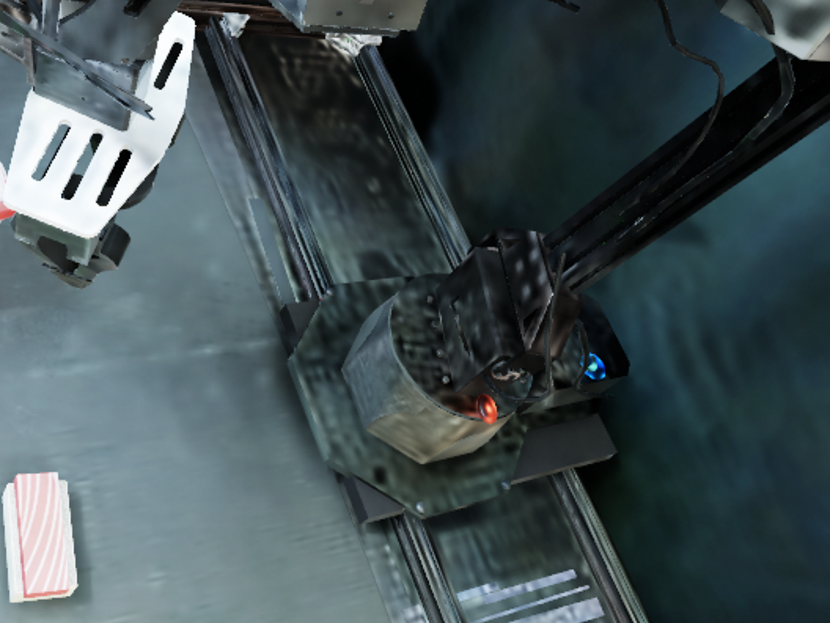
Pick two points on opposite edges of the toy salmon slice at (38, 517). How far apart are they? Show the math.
True size ~ 7.7 cm
Edges: (34, 473), (47, 595)
Size in the image = sqrt((47 - 34)**2 + (595 - 473)**2) = 123 px
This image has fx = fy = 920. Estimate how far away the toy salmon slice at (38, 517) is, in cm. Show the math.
Distance from the camera = focal length * true size / size in the image = 920 * 7.7 / 123 = 57.6 cm
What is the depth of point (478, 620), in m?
0.709
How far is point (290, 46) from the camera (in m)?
0.944
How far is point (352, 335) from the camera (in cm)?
74.5
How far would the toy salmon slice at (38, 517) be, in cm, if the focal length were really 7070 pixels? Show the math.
Distance from the camera = focal length * true size / size in the image = 7070 * 7.7 / 123 = 442.6 cm
